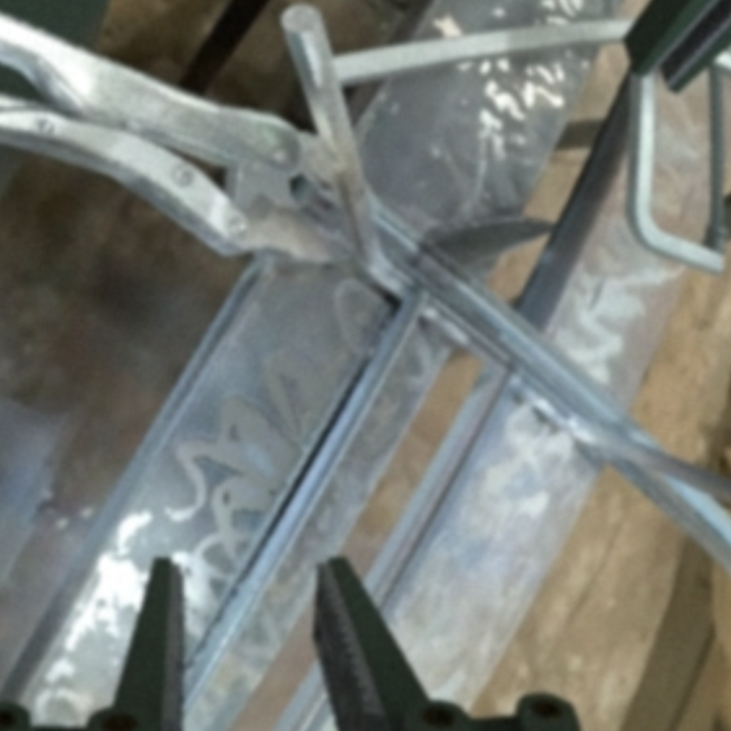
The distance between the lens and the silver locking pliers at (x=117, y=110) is 10.2 inches.
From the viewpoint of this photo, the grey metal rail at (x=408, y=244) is 14.7 inches away.
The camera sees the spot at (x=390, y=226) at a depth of 14.6 inches.
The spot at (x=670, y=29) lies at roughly 11.3 inches from the camera.
